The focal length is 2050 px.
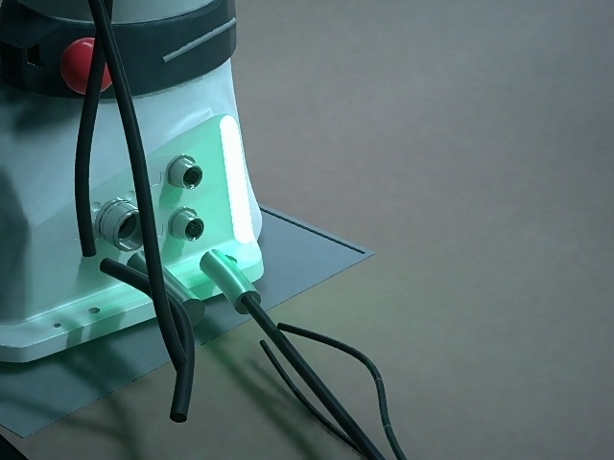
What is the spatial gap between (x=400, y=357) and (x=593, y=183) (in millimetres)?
228

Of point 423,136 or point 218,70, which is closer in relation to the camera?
point 218,70

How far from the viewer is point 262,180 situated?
1.187m

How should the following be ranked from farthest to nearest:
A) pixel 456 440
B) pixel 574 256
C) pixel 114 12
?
pixel 574 256
pixel 114 12
pixel 456 440

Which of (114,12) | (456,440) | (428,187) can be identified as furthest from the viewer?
(428,187)

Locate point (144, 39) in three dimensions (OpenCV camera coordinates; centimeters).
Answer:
(-8.0, -9.4, 100.8)

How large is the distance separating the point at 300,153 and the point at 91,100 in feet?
0.911

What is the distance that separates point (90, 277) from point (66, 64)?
11.0 cm

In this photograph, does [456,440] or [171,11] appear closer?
[456,440]

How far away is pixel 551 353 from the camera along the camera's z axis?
1012 mm

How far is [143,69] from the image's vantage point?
1.011 metres

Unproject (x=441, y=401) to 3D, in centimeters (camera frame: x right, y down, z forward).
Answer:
(6.4, 8.1, 97.3)

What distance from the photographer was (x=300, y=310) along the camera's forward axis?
1051 millimetres

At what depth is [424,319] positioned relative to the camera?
3.419 feet

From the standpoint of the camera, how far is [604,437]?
3.098 feet

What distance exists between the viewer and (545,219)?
3.740 feet

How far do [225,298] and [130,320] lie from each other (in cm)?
6.2

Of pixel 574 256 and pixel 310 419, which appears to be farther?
pixel 574 256

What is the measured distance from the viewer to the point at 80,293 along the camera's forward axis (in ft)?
3.363

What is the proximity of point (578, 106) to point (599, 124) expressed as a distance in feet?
0.091

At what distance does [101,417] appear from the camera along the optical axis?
962 mm

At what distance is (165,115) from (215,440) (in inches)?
6.99

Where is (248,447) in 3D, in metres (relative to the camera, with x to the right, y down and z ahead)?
(-0.027, 0.100, 0.939)
